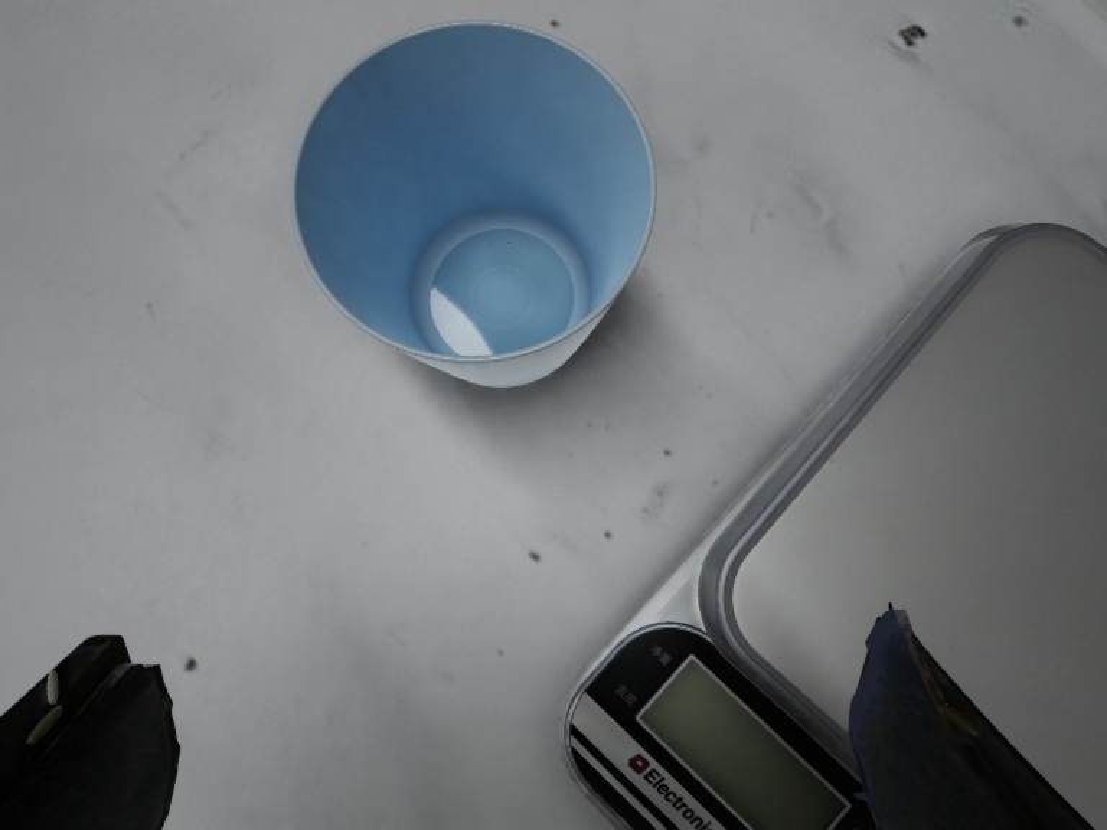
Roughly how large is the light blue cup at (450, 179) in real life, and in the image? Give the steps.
Real size: about 7.7 cm
Edges: (312, 111), (634, 271)
Size in the image = sqrt((634 - 312)^2 + (271 - 111)^2) = 360 px
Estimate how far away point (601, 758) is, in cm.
19.5
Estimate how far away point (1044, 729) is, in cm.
18.1
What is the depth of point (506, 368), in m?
0.166
